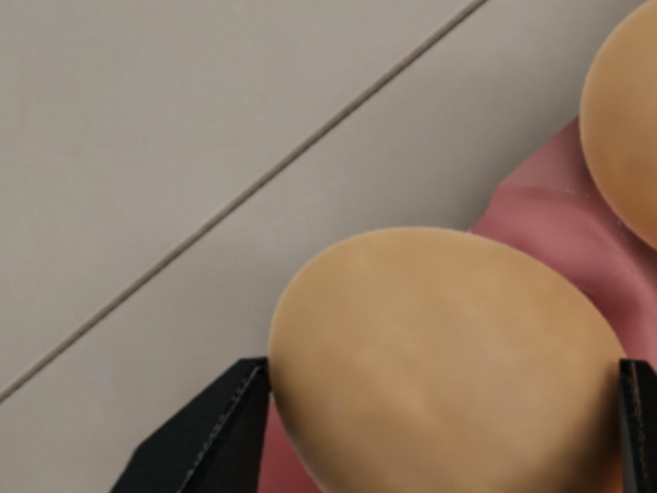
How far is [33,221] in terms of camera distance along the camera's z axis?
0.259 meters

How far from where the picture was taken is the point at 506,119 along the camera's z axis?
0.652 ft

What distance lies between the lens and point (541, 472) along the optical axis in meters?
0.111

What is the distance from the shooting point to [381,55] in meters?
0.213

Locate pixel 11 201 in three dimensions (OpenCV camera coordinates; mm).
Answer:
(-77, -13, 263)

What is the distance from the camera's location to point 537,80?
19.5 centimetres

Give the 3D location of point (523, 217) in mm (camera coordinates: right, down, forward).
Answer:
(35, -5, 168)

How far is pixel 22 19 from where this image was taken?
26.2cm

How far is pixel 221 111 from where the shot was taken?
0.766ft

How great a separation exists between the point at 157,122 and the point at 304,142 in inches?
1.59

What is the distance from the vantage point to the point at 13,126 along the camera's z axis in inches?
10.35
